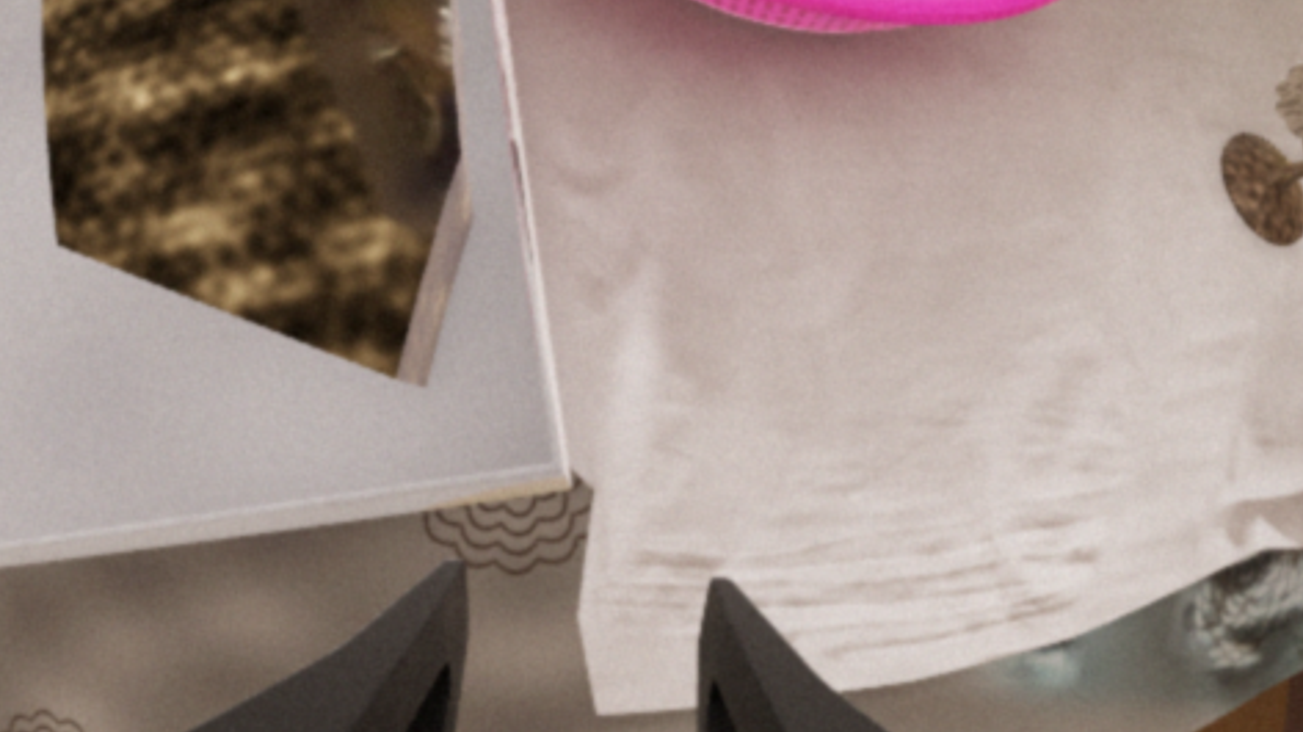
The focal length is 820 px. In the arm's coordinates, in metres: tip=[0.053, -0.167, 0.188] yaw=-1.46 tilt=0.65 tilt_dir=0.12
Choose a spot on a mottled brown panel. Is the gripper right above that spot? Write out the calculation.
Mottled brown panel: pixel (191, 95)
Going straight down, the gripper lands at: (590, 557)
Gap right in the image ≈ -0.160 m
Gap up in the image ≈ 0.155 m
Image right, in the arm's axes = (cos(yaw), sin(yaw)) = (cos(-1.46), sin(-1.46)) = (0.111, -0.994)
Image up, in the arm's axes = (-sin(yaw), cos(yaw)) = (0.994, 0.111)
Move = gap right * image right + gap up * image up = -0.160 * (0.111, -0.994) + 0.155 * (0.994, 0.111) = (0.136, 0.176) m
New position = tip + move = (0.053, -0.167) + (0.136, 0.176) = (0.189, 0.009) m
Length of the move = sqrt(0.136^2 + 0.176^2) = 0.222 m
Lined up (within 0.02 m)? 0.222 >= 0.02, so no
